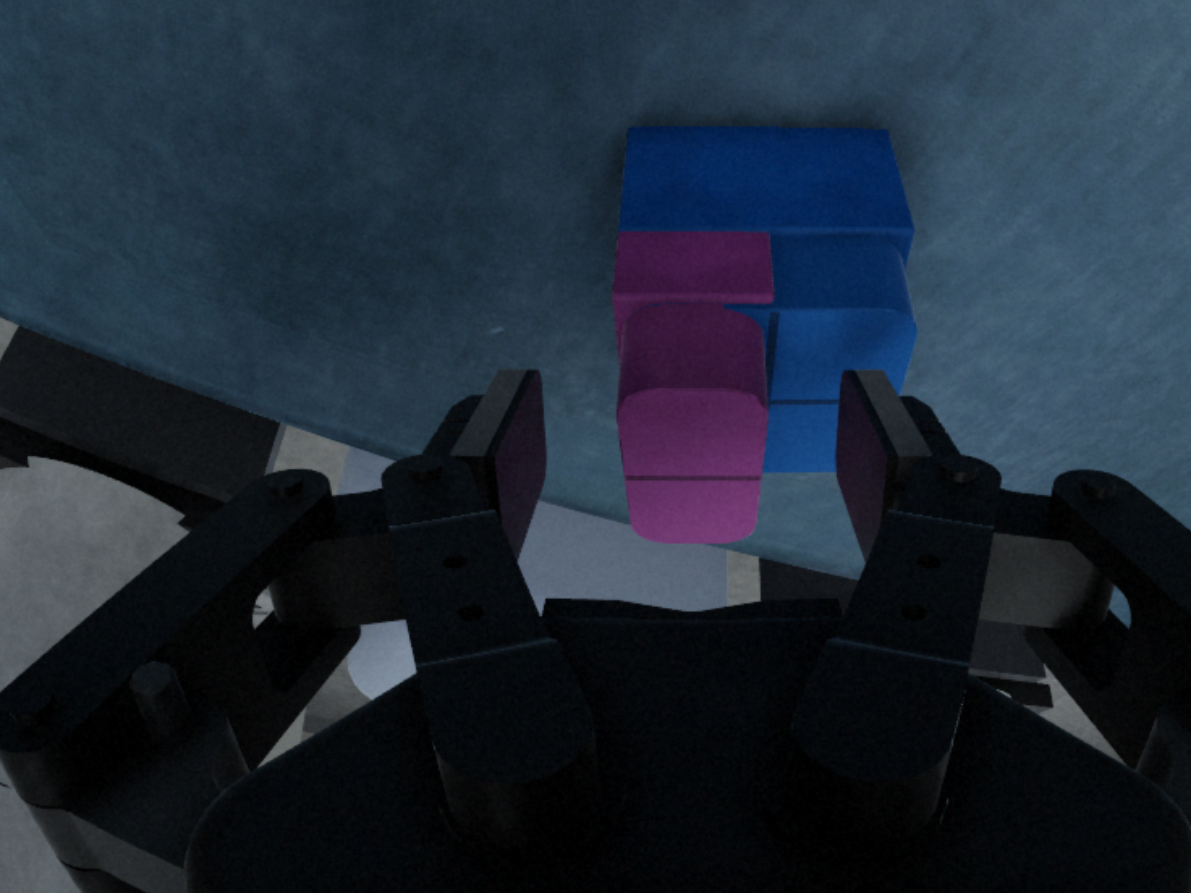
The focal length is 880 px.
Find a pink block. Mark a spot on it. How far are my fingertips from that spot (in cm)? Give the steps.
Where the fingertips would meet: pixel (691, 427), depth ~ 15.4 cm
Pink block: pixel (677, 469), depth ~ 17.4 cm
Ahead = object depth - fingertip depth = 17.4 - 15.4 = 2.0 cm
Right of the fingertips ~ -0.3 cm
Down from the fingertips ~ 1.1 cm
Total distance = sqrt(ahead**2 + right**2 + down**2) = sqrt(2.0**2 + (-0.3)**2 + 1.1**2) = 2.3 cm
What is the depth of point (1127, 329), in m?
0.262
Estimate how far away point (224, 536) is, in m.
0.092
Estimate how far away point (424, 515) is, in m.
0.100
